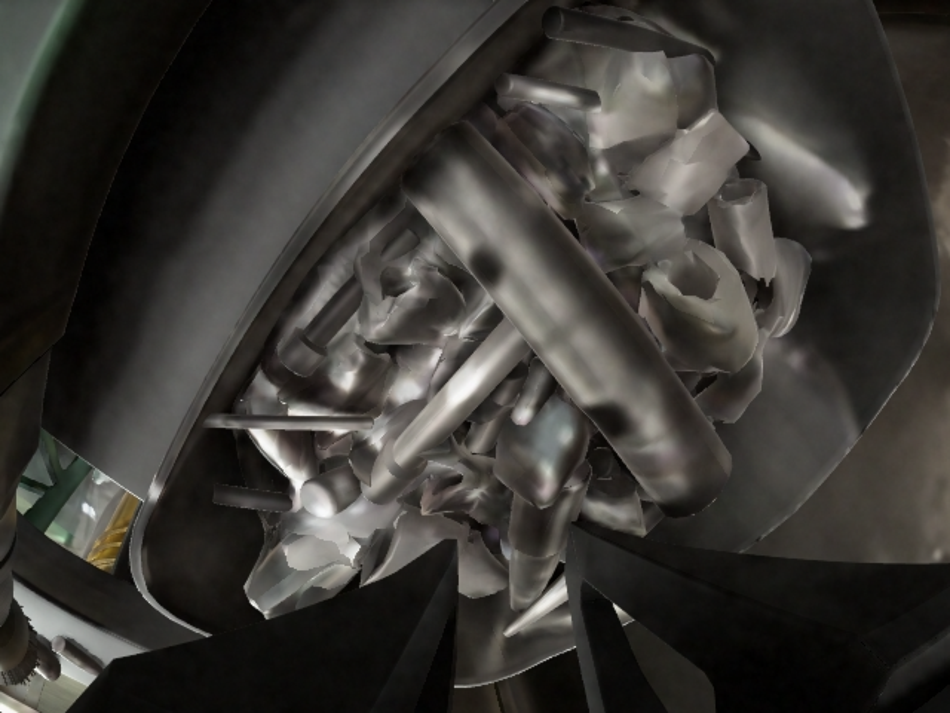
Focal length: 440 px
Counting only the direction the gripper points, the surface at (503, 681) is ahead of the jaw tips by nine centimetres.
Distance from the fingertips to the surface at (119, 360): eleven centimetres.
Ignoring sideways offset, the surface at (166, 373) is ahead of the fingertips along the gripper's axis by one centimetre.
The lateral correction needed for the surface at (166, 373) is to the left.
